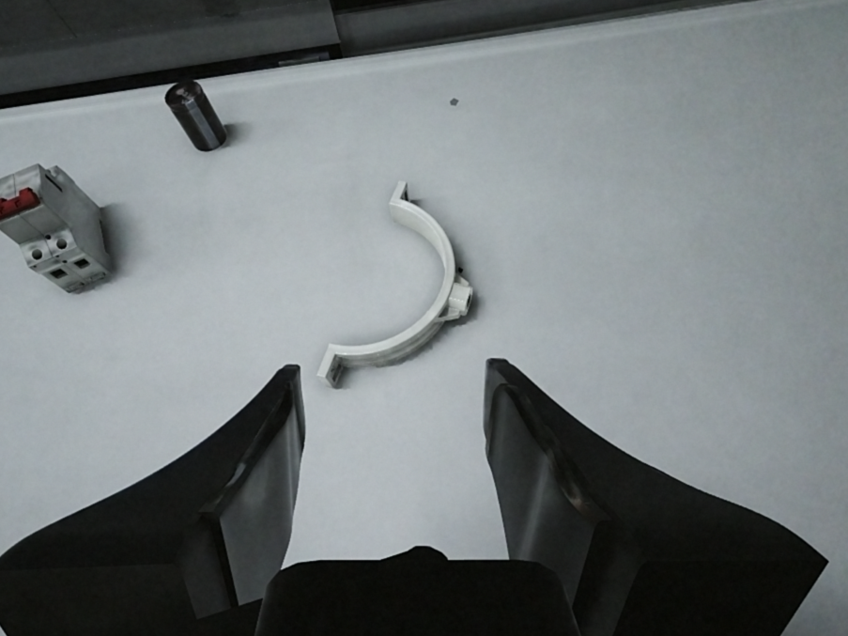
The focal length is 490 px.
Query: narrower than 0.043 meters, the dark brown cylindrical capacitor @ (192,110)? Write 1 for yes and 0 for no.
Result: 1
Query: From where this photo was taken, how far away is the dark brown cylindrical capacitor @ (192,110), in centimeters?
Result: 37.4 centimeters.
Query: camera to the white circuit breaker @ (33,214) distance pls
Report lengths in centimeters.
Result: 31.5 centimeters.
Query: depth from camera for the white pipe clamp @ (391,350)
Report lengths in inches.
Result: 11.7 inches.
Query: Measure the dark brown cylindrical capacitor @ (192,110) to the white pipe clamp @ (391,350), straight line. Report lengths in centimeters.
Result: 24.9 centimeters.
